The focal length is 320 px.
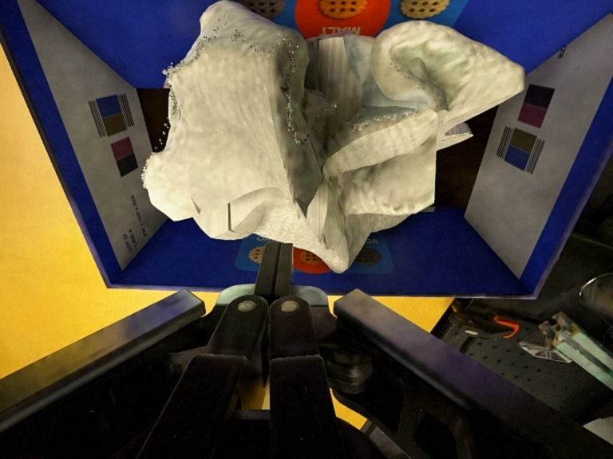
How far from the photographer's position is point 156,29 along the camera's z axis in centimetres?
14.9

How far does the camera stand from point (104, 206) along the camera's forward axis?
17.5 centimetres

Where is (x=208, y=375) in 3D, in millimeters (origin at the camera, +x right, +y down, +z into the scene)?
(-20, 30, 66)

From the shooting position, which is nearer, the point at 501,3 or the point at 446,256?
the point at 501,3

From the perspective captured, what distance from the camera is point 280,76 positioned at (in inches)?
3.79

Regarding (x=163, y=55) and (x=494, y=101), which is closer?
(x=494, y=101)

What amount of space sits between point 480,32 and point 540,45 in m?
0.036

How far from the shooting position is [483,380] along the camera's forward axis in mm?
66

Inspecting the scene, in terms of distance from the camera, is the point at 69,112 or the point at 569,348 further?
the point at 569,348

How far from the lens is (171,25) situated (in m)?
0.147

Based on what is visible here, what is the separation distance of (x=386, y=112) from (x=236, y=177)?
0.213 feet

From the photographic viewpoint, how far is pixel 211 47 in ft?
0.358

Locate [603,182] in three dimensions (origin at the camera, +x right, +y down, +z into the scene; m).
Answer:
(1.073, -0.169, 1.173)

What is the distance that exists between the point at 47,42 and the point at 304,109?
0.115 metres

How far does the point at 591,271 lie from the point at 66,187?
603mm

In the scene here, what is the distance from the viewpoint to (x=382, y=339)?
0.253 feet

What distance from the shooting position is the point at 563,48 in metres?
0.164

